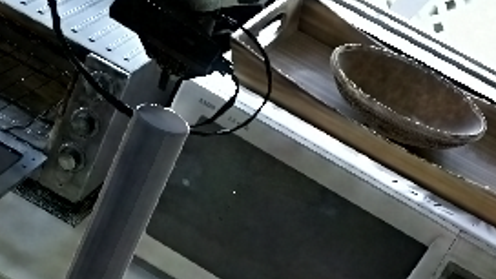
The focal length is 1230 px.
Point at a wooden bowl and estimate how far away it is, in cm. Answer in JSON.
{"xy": [387, 104], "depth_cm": 184.6}
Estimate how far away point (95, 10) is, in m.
1.860
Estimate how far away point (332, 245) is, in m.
1.674
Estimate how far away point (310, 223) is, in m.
1.673
